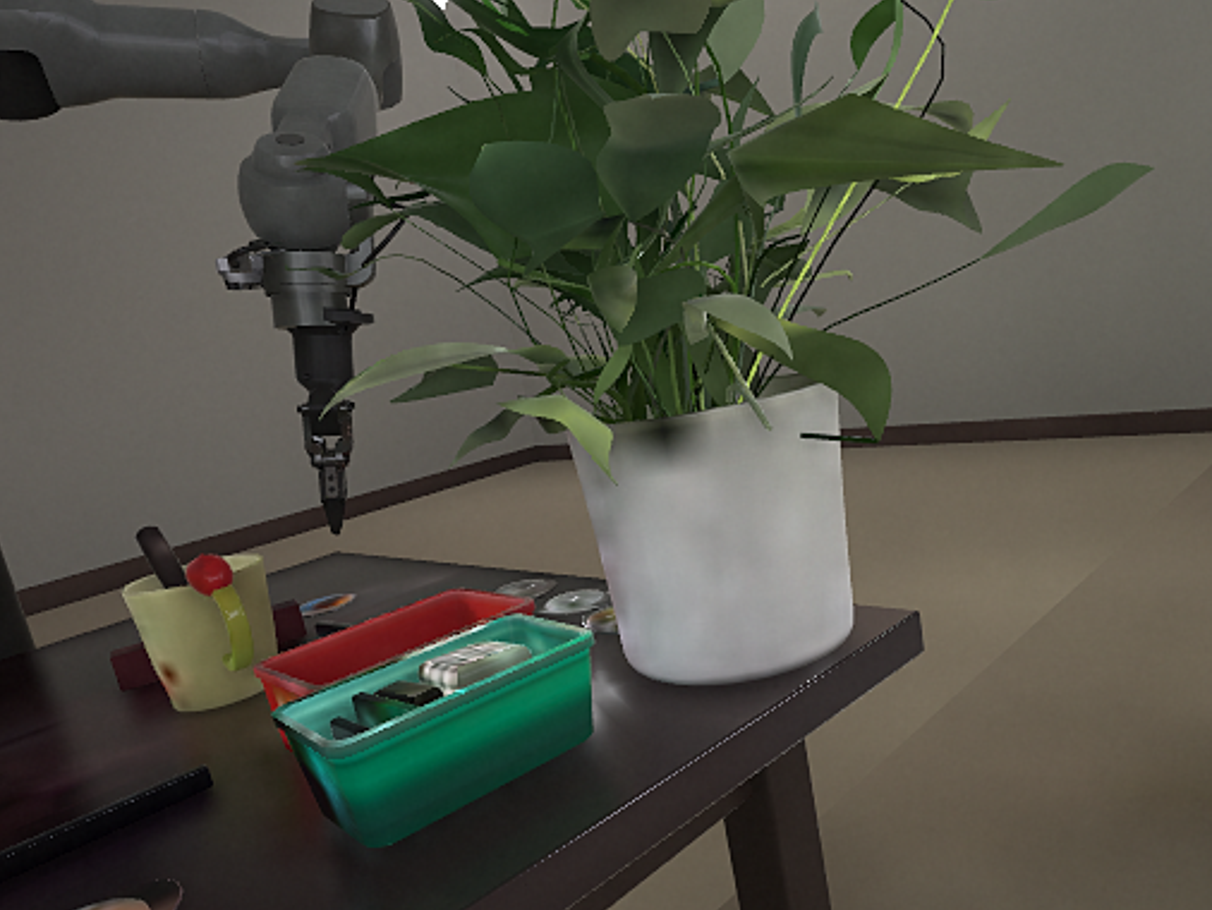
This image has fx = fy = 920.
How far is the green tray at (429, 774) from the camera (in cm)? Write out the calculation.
Actual size ≈ 14.7 cm
Opposite edges: (309, 785), (591, 672)
Apparent size = √((591 - 309)² + (785 - 672)²) = 304 px
Distance from the camera = focal length · actual size / apparent size = 920 · 14.7 / 304 = 44.5 cm
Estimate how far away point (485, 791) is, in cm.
45.6
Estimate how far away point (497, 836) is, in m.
0.417
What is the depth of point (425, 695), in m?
0.449
